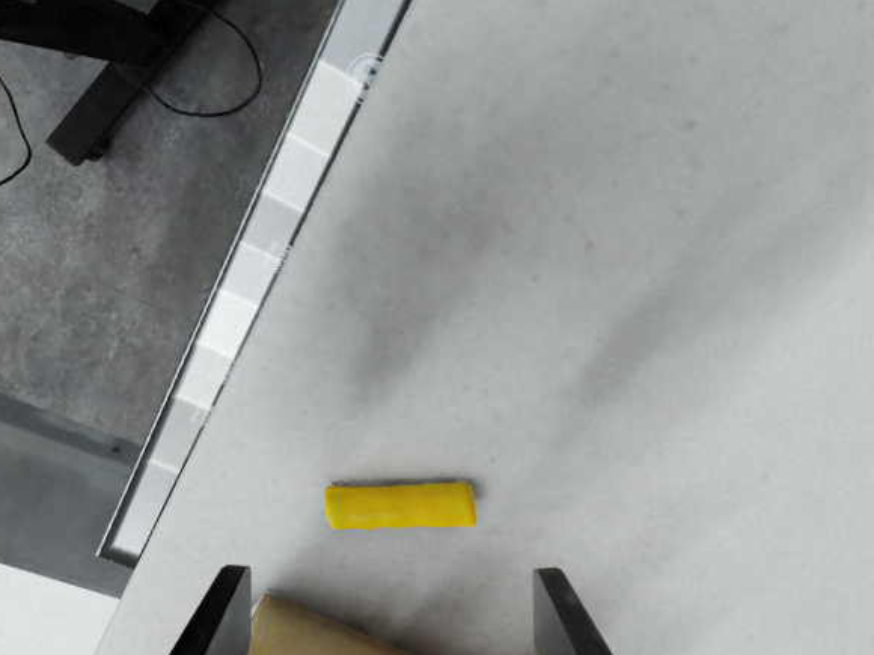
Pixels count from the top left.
How do I get my jaws over to the spot at 356,267? Need all three directions. Use inches. That's 0.4 inches to the left, 3.3 inches up and 0.7 inches forward.
how about the spot at 766,306, up or down from the gripper axis in the gripper cam? The gripper should go up.
The spot at 71,551: left or right of the hand? Left!
Is the spot at 71,551 still farther away than 3.7 inches along the line the tool tip is pointing? Yes
